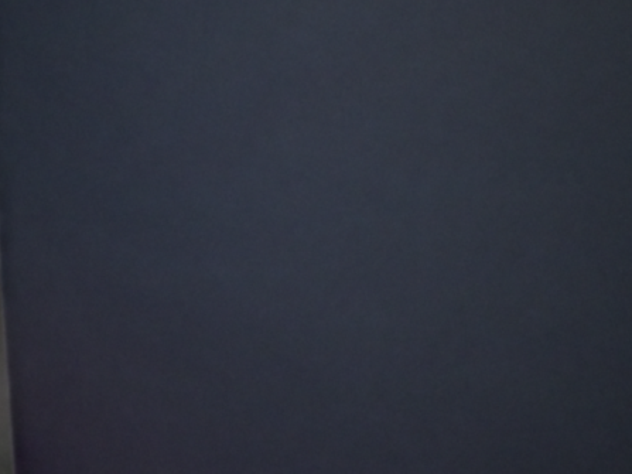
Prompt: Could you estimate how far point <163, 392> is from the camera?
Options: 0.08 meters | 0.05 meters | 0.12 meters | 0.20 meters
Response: 0.08 meters

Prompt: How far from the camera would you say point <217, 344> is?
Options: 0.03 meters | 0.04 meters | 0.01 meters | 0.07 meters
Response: 0.07 meters

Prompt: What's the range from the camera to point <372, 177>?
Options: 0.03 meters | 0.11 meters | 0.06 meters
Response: 0.06 meters

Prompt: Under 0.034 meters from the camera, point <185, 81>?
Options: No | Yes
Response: No

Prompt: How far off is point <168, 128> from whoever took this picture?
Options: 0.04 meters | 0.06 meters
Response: 0.06 meters

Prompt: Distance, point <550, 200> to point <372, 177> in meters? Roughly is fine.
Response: 0.01 meters

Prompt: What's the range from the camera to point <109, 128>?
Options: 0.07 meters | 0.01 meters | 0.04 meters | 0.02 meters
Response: 0.07 meters

